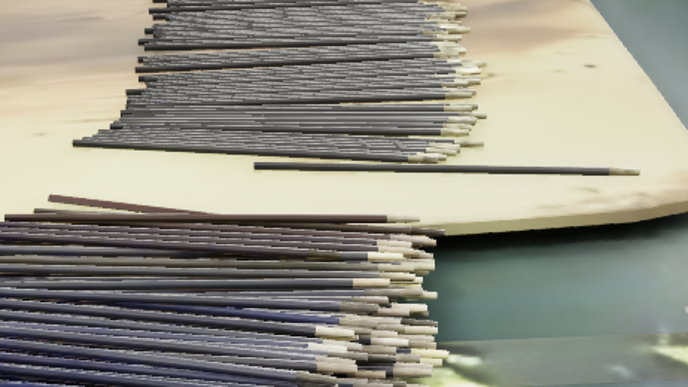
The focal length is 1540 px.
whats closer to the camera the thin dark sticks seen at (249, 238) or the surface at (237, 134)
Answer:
the thin dark sticks seen at (249, 238)
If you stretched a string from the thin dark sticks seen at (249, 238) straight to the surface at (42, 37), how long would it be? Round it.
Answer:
24 centimeters
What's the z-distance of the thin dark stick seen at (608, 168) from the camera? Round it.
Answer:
53 centimeters
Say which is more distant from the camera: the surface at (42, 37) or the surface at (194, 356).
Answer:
the surface at (42, 37)
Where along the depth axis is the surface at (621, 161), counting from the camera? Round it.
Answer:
54 centimeters
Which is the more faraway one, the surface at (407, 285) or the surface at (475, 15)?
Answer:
the surface at (475, 15)
